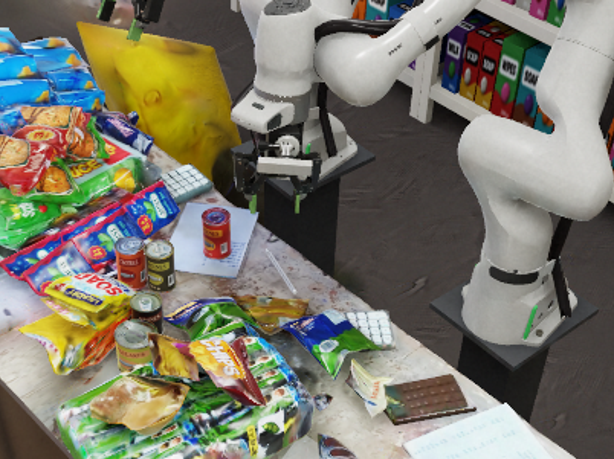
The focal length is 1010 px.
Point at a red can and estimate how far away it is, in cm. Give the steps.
Pixel: (217, 241)
Edges: (215, 207), (217, 260)
Size in the image = sqrt((217 - 215)^2 + (260 - 207)^2) = 53 px
True size ≈ 10.1 cm
Distance = focal length * true size / size in the image = 1010 * 10.1 / 53 = 192.5 cm
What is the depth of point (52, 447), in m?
1.776
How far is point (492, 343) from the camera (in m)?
1.788
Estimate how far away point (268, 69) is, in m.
1.498
